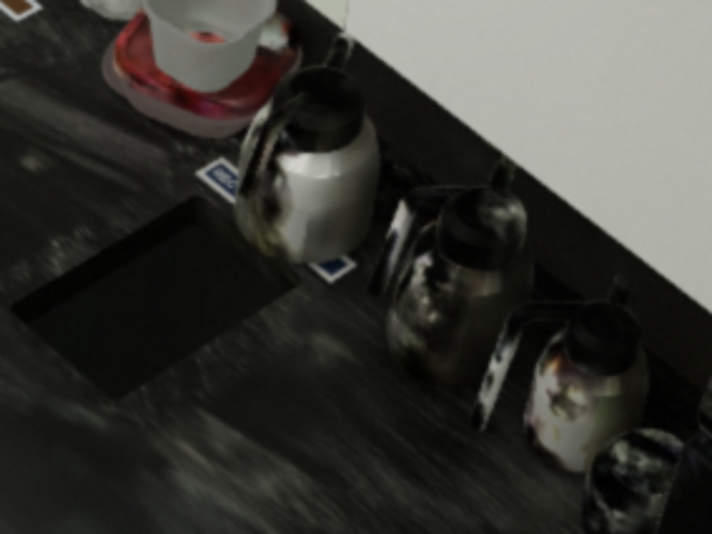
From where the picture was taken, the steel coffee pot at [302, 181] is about 2.90 m away.
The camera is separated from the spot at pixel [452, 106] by 2.46 m.
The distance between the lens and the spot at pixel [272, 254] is 2.96 m.
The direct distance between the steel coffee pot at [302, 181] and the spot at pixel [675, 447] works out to 0.42 m.
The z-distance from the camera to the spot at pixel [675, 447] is 2.74 m.
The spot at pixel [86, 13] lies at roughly 3.17 m from the camera.
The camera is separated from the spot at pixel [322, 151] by 2.89 m.
